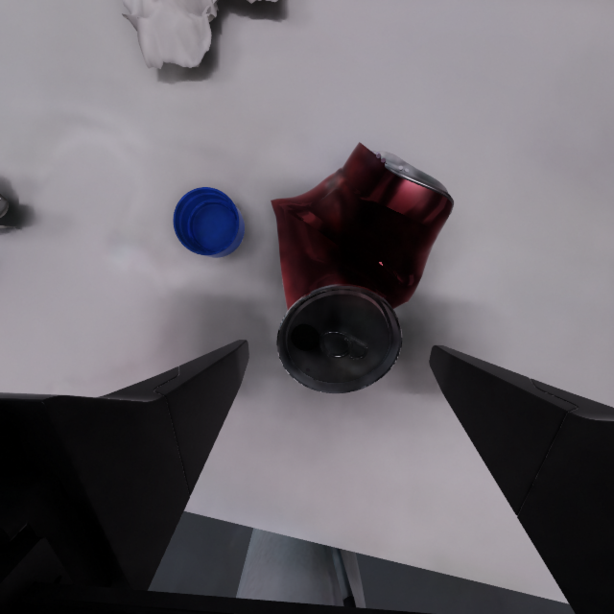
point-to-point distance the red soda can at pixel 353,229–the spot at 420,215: 29 mm
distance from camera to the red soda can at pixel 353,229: 108 mm
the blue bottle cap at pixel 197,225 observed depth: 143 mm
